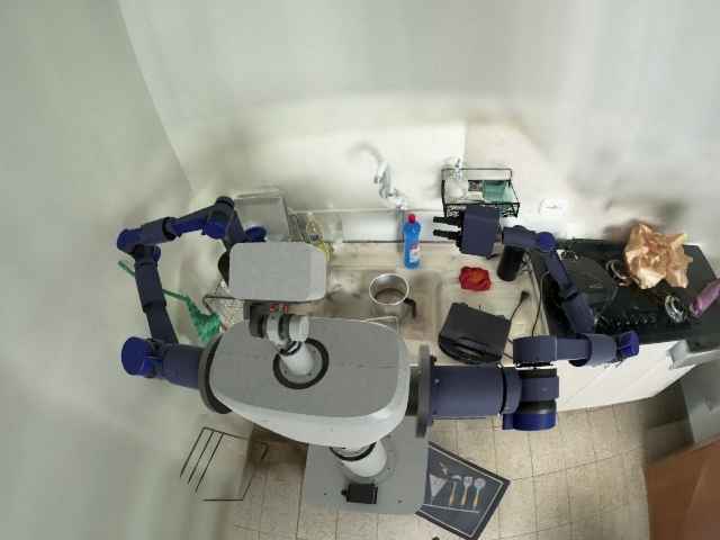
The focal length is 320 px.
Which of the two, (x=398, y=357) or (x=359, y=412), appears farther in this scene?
(x=398, y=357)

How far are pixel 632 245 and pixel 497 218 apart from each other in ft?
2.857

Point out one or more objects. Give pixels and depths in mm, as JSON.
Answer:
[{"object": "metal pot", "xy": [395, 291], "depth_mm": 1290}, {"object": "crumpled light-brown bag", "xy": [655, 262], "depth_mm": 926}, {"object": "red cloth", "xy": [479, 281], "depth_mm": 1186}, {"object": "dark grey sandwich grill", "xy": [477, 335], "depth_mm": 966}, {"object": "white bottle", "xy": [458, 183], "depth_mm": 996}, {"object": "black wire wall basket", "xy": [511, 212], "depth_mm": 991}]

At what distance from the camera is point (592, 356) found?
0.532 metres

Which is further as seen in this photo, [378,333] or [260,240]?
[260,240]

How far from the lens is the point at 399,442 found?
131.2 centimetres

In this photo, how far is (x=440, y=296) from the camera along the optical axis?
1.214 m

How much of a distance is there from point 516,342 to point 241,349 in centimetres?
47.5

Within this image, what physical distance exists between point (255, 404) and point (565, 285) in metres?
0.764

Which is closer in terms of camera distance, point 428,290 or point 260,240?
point 260,240

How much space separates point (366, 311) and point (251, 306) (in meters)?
0.933

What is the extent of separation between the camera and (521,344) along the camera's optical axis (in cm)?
49.7

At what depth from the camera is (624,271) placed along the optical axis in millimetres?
1002

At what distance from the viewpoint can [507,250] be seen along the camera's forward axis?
1.088 metres

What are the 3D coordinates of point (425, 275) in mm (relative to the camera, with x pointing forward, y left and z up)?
(1289, -268, -21)

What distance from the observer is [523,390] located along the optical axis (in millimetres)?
465

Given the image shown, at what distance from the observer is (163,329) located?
689mm

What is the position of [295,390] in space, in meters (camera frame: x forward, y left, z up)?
(0.446, 0.096, -0.179)
